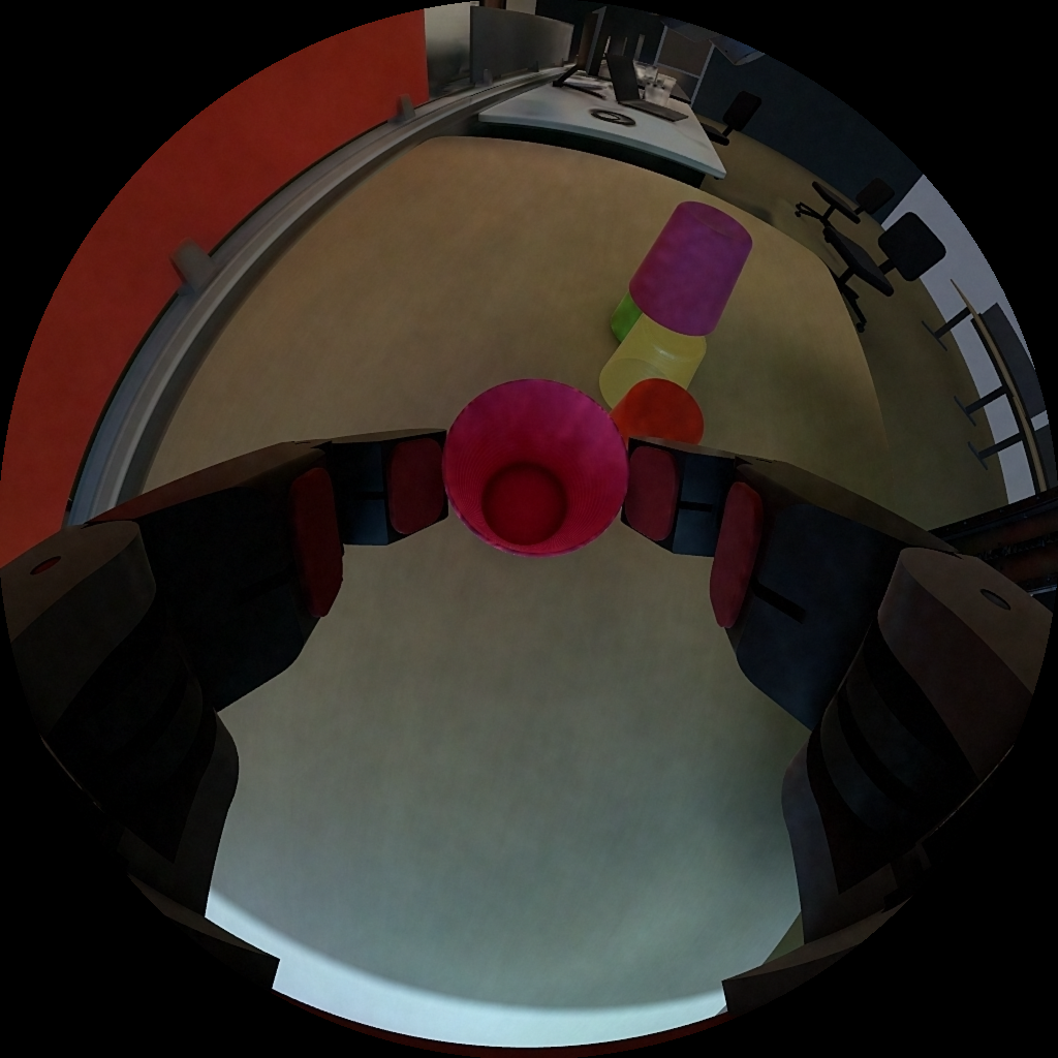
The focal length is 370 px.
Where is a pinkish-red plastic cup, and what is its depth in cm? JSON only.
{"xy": [573, 475], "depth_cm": 20.3}
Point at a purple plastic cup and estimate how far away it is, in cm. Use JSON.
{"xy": [692, 298], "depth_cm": 19.2}
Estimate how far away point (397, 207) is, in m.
0.359
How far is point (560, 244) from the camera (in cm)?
35.0
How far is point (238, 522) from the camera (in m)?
0.051
